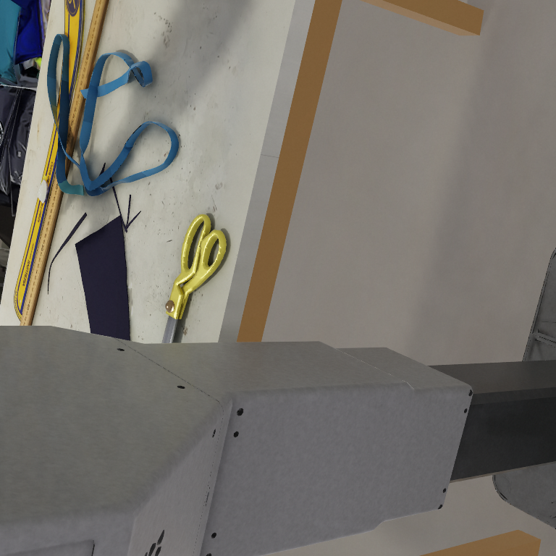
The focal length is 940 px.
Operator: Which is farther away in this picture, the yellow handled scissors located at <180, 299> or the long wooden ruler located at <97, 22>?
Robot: The long wooden ruler
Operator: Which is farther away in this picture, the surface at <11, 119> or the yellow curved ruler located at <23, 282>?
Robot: The surface at <11, 119>
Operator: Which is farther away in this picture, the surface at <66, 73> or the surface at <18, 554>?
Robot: The surface at <66, 73>
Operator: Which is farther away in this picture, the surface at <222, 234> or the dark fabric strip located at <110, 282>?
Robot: The dark fabric strip located at <110, 282>
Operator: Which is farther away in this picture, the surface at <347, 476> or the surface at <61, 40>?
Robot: The surface at <61, 40>
